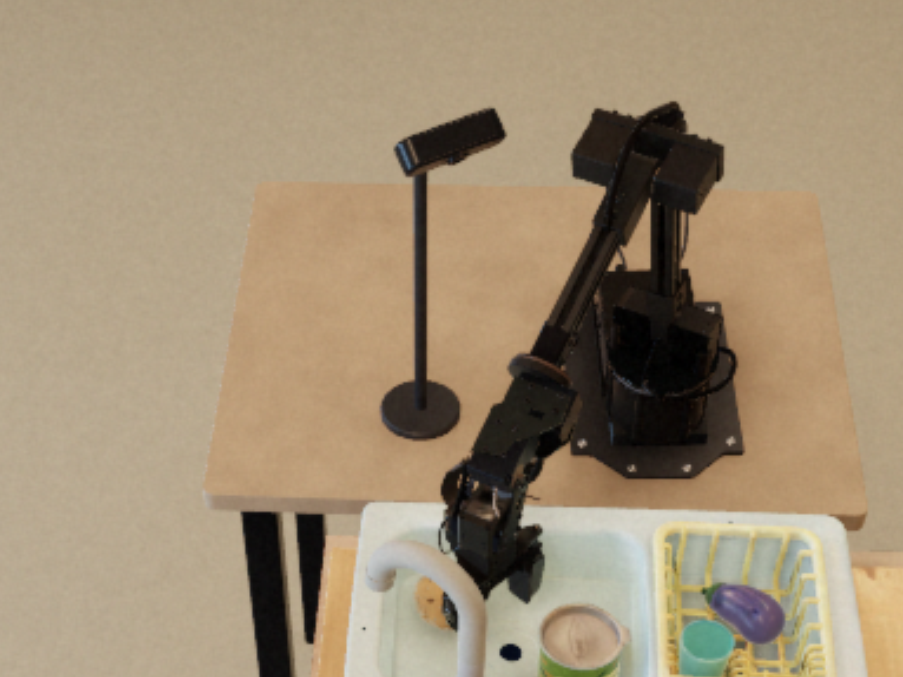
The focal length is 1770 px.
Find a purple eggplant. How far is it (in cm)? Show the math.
Pixel: (741, 614)
Edges: (718, 582), (779, 636)
Size in the image = √((779 - 718)² + (636 - 582)²) = 81 px
Real size ≈ 6.6 cm
Distance = focal length · real size / size in the image = 1770 · 6.6 / 81 = 144.2 cm
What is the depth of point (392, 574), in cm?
122.1
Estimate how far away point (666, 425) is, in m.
1.60
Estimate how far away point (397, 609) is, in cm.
145.9
